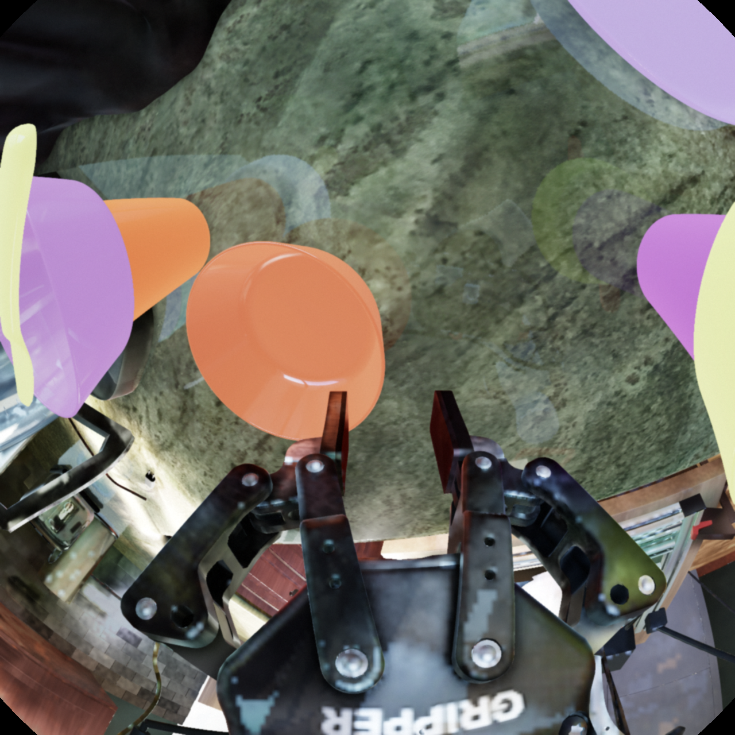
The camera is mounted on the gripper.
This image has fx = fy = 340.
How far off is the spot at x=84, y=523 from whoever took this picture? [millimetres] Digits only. 588
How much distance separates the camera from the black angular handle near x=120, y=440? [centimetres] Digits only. 25.2
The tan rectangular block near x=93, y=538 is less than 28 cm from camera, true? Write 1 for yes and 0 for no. 0
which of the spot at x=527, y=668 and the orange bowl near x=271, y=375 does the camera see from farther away orange bowl near x=271, y=375
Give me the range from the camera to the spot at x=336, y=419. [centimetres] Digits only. 11.8
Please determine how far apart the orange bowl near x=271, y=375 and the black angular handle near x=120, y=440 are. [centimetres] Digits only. 17.3
